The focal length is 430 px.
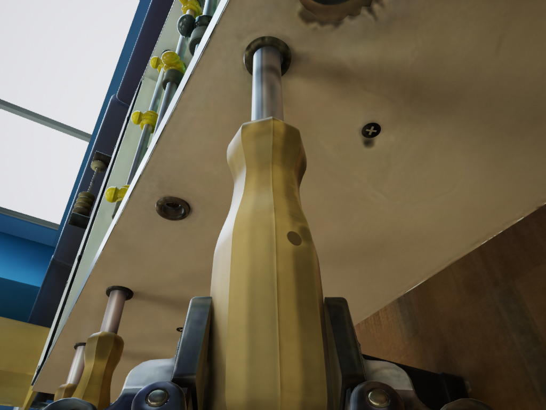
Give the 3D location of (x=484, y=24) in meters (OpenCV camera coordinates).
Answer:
(0.116, -0.099, 0.234)

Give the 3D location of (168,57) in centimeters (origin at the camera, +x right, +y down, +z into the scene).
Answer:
(-16.9, -23.8, 68.8)

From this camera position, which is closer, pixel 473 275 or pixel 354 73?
pixel 354 73

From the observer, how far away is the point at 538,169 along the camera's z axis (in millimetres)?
316

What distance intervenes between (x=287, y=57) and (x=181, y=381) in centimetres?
19.0

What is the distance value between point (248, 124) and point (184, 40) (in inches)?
26.37

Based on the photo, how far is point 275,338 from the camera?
0.113 meters

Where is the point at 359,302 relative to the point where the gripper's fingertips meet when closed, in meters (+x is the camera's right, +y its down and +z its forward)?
(0.094, 0.067, 0.314)

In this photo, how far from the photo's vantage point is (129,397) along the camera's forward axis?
0.105m

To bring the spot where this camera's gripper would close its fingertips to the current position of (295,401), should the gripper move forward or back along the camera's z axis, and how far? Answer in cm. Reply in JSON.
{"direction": "back", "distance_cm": 3.9}

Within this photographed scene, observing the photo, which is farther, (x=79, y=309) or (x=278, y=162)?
(x=79, y=309)

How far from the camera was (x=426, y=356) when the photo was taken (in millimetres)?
1085

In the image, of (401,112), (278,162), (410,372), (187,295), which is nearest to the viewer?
(278,162)

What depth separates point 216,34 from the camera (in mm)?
236

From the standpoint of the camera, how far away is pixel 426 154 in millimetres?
303

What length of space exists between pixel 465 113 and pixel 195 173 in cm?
18.9

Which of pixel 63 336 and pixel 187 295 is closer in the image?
pixel 187 295

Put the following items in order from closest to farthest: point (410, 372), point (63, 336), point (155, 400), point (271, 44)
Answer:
point (155, 400), point (271, 44), point (63, 336), point (410, 372)

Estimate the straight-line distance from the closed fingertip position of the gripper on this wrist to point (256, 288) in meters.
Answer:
0.024

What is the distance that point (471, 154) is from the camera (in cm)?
30.4

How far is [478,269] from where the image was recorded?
1039mm

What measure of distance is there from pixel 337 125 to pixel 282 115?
8.7 cm

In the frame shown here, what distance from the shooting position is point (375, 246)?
1.261 feet

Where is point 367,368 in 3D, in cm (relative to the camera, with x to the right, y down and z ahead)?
(2.5, 4.3, 11.3)

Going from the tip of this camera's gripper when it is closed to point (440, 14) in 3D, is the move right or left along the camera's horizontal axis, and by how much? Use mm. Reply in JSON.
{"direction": "right", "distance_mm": 91}

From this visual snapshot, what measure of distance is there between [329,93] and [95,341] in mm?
298

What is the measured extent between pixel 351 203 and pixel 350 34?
14.1 centimetres
